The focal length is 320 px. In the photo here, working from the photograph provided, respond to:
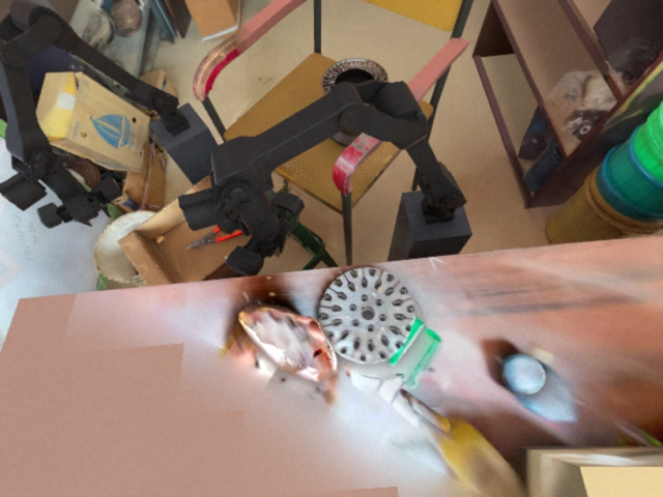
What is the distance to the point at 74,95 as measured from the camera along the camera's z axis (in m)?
0.997

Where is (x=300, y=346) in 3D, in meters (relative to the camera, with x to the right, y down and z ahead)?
(-0.036, 0.116, 0.384)

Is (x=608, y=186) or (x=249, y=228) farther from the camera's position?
(x=608, y=186)

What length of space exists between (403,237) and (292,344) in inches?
22.42

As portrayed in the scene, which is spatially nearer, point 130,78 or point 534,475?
point 534,475

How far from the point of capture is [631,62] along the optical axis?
2.646 feet

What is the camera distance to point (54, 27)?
1.984ft

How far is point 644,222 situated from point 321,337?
1.018 meters

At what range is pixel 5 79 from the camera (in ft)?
1.964

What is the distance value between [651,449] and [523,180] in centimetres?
119.5

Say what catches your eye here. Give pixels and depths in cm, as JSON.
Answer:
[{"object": "cardboard box", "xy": [114, 135], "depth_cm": 113.1}, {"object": "slotted grey disc", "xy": [392, 322], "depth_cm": 40.4}]

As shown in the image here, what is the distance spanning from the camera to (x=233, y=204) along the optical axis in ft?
1.540

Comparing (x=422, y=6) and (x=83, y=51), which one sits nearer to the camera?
(x=83, y=51)

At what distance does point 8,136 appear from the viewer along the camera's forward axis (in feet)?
2.182

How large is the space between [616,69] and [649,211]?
375mm

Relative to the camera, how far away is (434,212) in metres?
0.749

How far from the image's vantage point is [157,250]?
2.615 feet

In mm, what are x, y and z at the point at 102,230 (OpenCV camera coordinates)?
(-796, -63, 1122)
